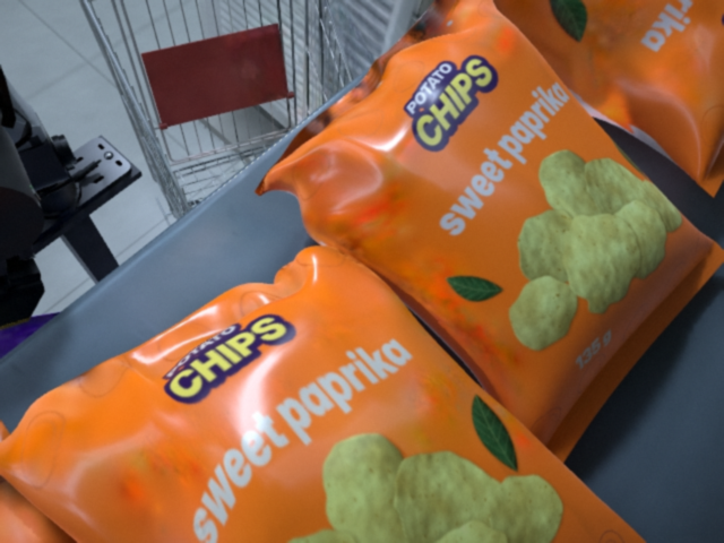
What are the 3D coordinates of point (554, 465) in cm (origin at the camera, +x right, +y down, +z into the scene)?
(9.4, 9.4, 27.5)

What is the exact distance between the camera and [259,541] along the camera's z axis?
21.6cm

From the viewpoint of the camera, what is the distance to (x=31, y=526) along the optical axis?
249 millimetres

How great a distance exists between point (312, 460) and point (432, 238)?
12.5cm

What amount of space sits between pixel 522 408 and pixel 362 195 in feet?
0.459

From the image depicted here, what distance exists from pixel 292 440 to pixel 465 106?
196mm

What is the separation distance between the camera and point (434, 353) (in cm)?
28.3

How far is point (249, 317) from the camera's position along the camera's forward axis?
285mm

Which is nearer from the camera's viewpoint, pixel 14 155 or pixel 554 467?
pixel 554 467

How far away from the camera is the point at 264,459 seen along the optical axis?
8.93 inches

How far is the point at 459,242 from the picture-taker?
29.0 centimetres

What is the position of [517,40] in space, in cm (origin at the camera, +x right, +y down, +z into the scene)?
(9.3, -13.8, 33.8)

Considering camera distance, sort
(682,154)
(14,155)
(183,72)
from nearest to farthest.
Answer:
(14,155) → (682,154) → (183,72)

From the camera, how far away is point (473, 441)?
25.8cm

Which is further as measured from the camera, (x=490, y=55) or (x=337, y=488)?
(x=490, y=55)

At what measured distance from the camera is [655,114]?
15.72 inches

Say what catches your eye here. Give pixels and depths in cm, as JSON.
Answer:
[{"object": "wire shopping cart", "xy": [187, 89], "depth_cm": 114.2}, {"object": "orange chip bag", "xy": [560, 308], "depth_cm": 29.1}]

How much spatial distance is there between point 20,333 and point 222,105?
0.794 m
